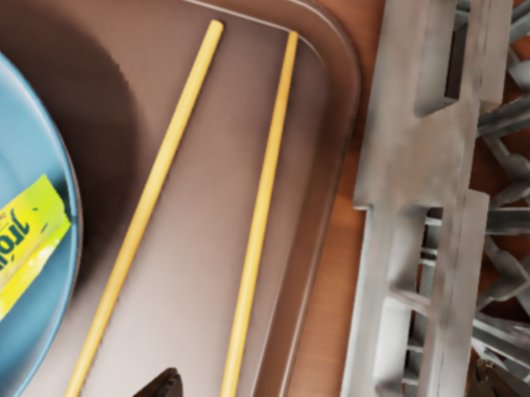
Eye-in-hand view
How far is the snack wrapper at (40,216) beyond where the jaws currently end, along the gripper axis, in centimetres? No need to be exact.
8 centimetres
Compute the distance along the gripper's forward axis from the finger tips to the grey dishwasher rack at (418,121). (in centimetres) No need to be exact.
9 centimetres
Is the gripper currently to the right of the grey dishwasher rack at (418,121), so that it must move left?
no
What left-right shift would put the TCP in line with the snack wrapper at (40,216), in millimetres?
left by 111 millimetres
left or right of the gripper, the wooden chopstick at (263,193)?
left
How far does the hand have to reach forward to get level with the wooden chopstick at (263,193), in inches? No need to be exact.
5 inches
